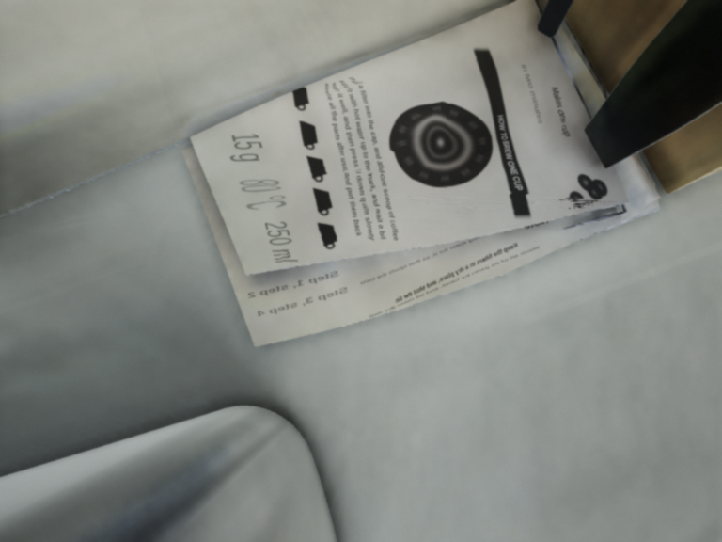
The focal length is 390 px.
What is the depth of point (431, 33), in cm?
21.0
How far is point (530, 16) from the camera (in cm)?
20.2
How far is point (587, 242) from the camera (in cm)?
19.2
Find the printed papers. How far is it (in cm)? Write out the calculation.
Position in the image: (409, 135)
Edges: (233, 243), (583, 101)
Span in pixels = √((583 − 233)² + (243 − 101)²) = 378 px
Actual span ≈ 18.6 cm
Distance from the camera = focal length × actual span / span in pixels = 390 × 18.6 / 378 = 19.2 cm
